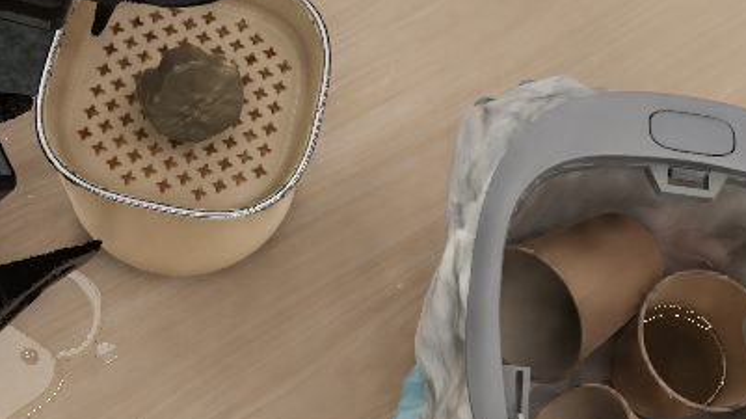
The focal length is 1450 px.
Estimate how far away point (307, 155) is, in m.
0.751
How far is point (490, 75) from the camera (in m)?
0.940
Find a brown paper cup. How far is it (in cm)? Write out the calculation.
Location: (676, 345)
Edges: (678, 272), (696, 412)
Apparent size = √((696 - 678)² + (412 - 272)²) = 141 px
True size ≈ 7.1 cm
Distance = focal length × true size / apparent size = 1450 × 7.1 / 141 = 73.0 cm
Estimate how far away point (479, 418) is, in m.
0.596
